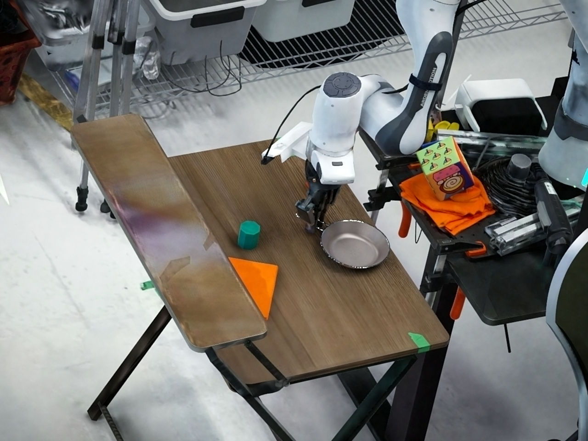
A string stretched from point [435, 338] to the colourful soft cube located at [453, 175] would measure 1.2 ft.
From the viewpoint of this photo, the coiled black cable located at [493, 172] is 14.6 ft away.
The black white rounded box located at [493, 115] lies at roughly 14.9 ft from the camera.
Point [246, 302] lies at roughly 13.1 ft from the camera.
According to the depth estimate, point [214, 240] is 13.5 ft from the camera.
